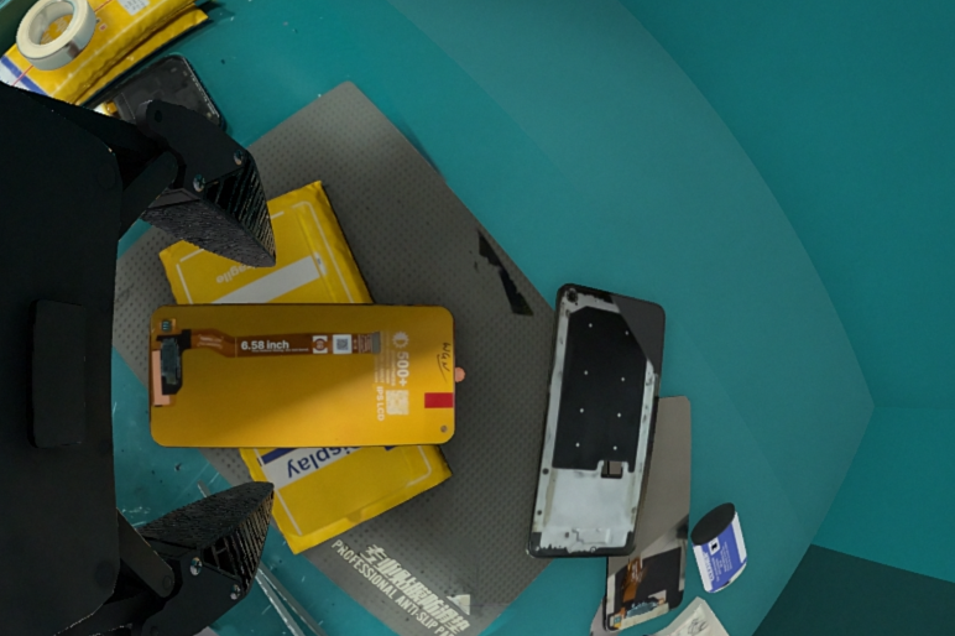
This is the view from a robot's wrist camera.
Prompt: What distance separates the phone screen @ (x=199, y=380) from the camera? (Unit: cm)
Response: 21.0

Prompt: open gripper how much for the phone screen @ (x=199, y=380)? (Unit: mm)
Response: 70

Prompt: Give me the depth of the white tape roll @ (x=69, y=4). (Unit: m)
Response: 0.149

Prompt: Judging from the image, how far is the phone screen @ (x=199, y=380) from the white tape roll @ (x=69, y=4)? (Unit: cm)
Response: 24.3

